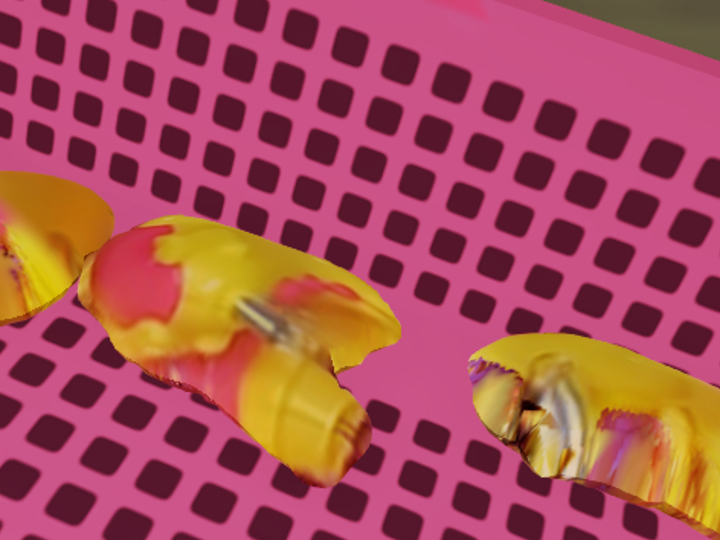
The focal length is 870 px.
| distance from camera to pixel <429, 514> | 19.3 cm |
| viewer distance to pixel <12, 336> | 20.4 cm |
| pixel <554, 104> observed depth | 20.3 cm |
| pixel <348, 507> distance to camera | 19.0 cm |
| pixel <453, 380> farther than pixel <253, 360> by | 3.9 cm |
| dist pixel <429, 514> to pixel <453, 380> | 4.1 cm |
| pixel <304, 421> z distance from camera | 18.0 cm |
